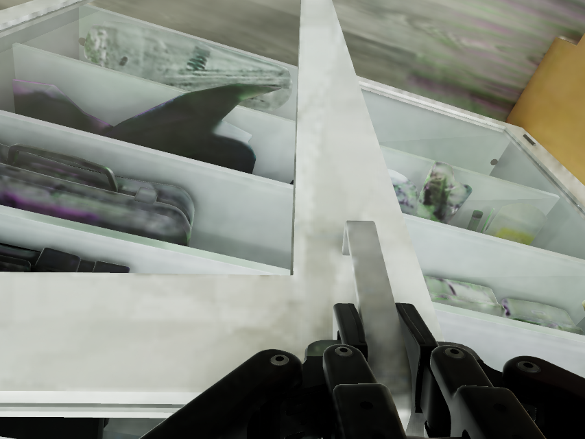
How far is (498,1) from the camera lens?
113.5 centimetres

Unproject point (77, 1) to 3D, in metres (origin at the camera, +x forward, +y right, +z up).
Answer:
(0.900, -0.454, 0.461)

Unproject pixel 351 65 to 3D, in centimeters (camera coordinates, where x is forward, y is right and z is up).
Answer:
(49.6, 6.9, 18.0)

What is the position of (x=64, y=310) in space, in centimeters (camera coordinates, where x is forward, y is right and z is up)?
(18.6, -10.0, -4.0)

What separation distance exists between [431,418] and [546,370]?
3.4 cm

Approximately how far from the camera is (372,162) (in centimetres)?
30.0

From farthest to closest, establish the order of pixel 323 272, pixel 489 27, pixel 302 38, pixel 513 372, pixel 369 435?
pixel 489 27 > pixel 302 38 > pixel 323 272 > pixel 513 372 > pixel 369 435

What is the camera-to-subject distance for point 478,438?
8.5cm

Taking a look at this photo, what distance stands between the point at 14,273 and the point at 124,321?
0.226 feet

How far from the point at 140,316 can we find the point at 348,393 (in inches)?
4.69

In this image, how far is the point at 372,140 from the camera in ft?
1.086

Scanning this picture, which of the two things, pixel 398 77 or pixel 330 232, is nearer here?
pixel 330 232

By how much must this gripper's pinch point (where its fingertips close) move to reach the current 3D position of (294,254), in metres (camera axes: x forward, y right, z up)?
(0.052, -0.030, 0.025)

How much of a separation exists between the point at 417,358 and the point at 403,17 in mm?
1224

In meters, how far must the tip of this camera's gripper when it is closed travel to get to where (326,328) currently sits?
0.021

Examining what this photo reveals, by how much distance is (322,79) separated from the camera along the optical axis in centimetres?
45.2

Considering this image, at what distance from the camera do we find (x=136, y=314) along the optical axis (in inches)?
7.27

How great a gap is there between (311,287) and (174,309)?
62mm

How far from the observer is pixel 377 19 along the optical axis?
3.836 ft

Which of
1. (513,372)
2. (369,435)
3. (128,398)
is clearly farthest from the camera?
(128,398)

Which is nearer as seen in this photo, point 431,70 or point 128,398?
point 128,398

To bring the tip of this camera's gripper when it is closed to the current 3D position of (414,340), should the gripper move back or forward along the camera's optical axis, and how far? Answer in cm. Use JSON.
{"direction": "back", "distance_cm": 3.1}

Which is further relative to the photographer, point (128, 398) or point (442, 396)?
point (128, 398)

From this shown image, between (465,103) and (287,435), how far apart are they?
136.6cm

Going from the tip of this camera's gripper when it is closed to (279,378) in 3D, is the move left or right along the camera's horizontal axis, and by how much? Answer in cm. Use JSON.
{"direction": "left", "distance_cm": 3.4}

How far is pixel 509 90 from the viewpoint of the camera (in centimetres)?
127.4

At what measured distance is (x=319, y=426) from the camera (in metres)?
0.115
